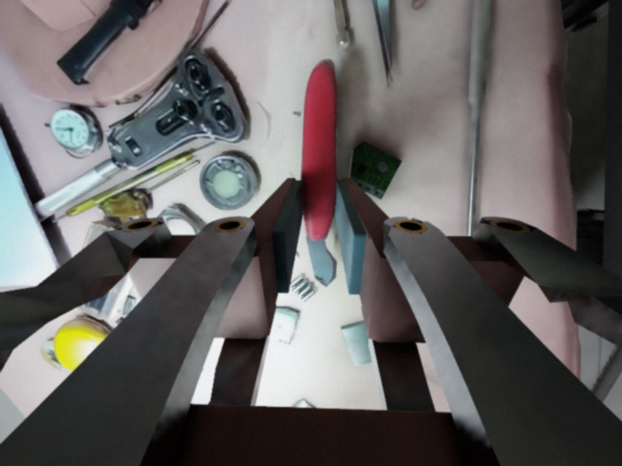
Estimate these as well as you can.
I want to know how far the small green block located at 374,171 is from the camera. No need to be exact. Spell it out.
five inches
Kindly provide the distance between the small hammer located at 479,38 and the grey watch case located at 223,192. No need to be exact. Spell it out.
six inches
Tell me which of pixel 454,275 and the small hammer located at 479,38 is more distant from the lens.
the small hammer located at 479,38
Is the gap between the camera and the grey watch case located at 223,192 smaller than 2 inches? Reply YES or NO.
NO
